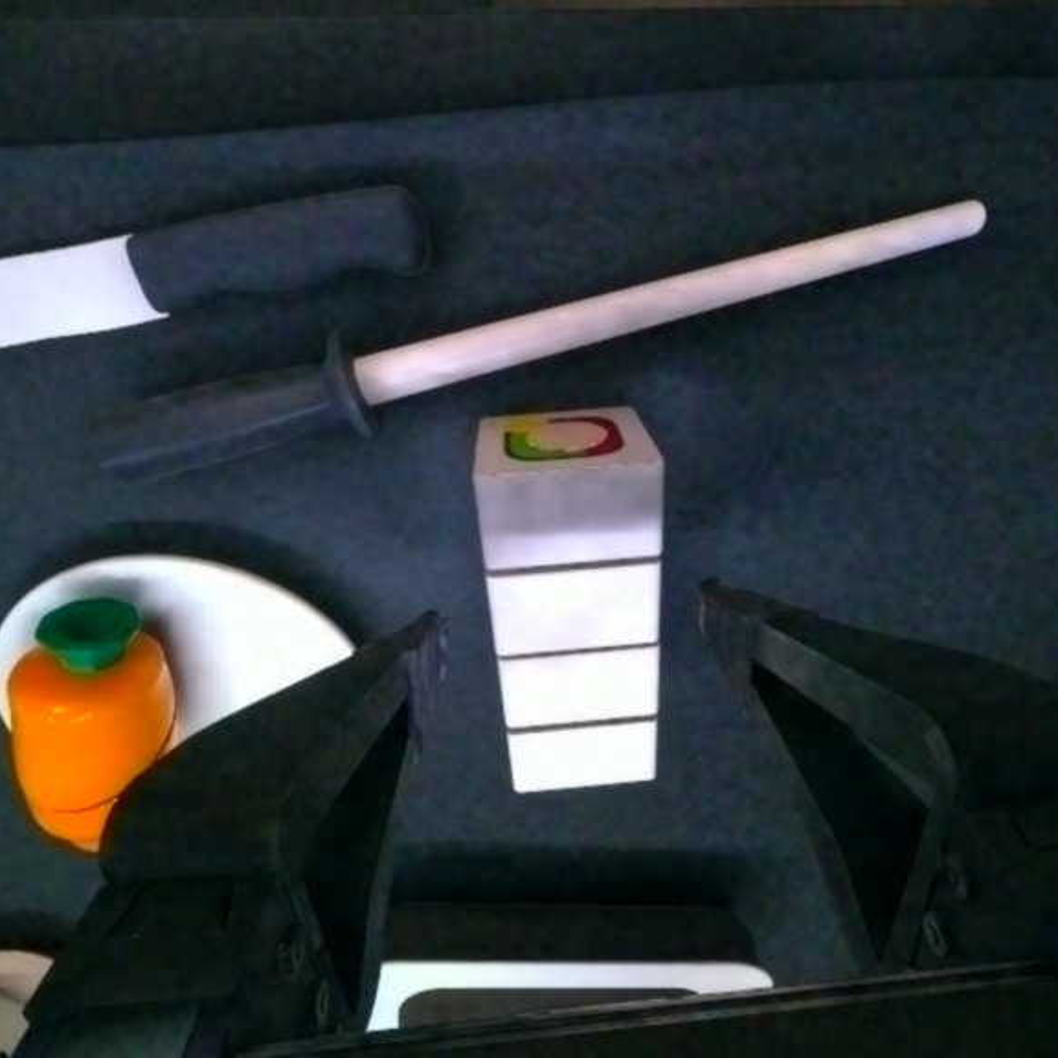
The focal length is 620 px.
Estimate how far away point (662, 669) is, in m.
0.190
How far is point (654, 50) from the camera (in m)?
0.119
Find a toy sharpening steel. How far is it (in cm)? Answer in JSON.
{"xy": [206, 410], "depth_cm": 12.4}
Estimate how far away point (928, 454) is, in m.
0.162
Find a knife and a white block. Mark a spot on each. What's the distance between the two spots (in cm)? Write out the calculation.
Knife: pixel (258, 241), depth ~ 11.8 cm
White block: pixel (603, 616), depth ~ 13.3 cm
Offset in the image plane ~ 9.9 cm
Depth offset = 13.3 - 11.8 = 1.5 cm
Straight-line distance = sqrt(offset in the image plane**2 + depth offset**2) = sqrt(9.9**2 + 1.5**2) = 10.0 cm
